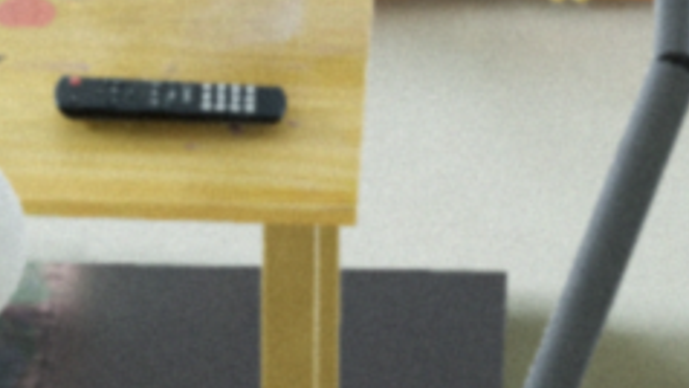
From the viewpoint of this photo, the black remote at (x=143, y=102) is 299 cm away.
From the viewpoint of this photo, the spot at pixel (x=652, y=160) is 257 cm away.
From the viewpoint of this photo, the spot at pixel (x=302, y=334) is 307 cm away.
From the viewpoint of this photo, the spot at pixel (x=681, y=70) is 257 cm away.
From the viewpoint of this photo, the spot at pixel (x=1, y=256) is 256 cm away.
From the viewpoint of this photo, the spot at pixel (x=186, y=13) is 311 cm away.
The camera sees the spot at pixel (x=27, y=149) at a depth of 297 cm.
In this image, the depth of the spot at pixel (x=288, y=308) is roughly 306 cm.
